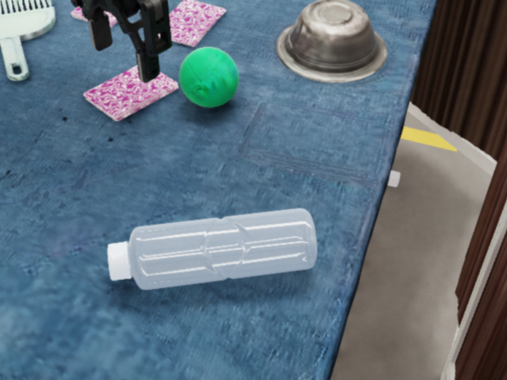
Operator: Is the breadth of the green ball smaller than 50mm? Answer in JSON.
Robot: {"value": false}
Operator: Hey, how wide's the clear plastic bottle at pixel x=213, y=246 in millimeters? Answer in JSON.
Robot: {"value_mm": 52}
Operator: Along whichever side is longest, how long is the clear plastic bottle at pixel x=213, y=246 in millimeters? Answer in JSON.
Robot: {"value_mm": 158}
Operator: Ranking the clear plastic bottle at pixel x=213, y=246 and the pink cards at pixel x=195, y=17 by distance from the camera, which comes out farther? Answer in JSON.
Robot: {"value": "pink cards"}
